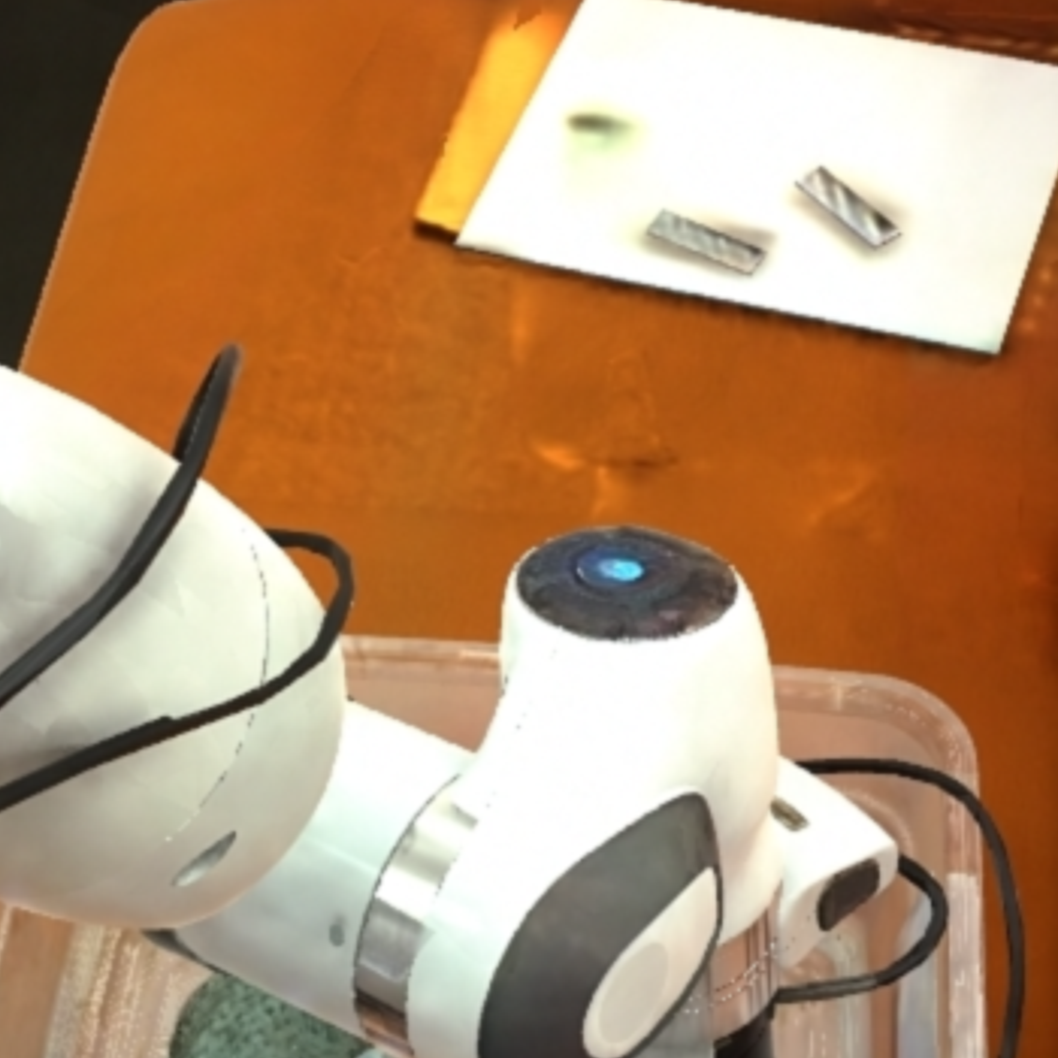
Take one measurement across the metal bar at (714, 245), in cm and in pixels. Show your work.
Real span ≈ 6.1 cm
Opposite edges: (653, 220), (758, 264)
Apparent span = sqrt((758 - 653)^2 + (264 - 220)^2) = 114 px
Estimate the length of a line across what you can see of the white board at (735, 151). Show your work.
Real span ≈ 28.2 cm
Opposite edges: (526, 110), (1045, 214)
Apparent span = sqrt((1045 - 526)^2 + (214 - 110)^2) = 529 px
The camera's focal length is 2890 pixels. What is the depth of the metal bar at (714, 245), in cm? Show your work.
Distance from the camera = focal length * real span / apparent span = 2890 * 6.1 / 114 = 154.6 cm
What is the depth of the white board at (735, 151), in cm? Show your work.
Distance from the camera = focal length * real span / apparent span = 2890 * 28.2 / 529 = 154.1 cm
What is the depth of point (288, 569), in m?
0.677
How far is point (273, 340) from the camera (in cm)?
148.0
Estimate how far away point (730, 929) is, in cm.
94.3
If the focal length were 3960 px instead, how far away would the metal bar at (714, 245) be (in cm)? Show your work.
Distance from the camera = focal length * real span / apparent span = 3960 * 6.1 / 114 = 211.9 cm
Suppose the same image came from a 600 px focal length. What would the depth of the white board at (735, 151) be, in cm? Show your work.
Distance from the camera = focal length * real span / apparent span = 600 * 28.2 / 529 = 32.0 cm
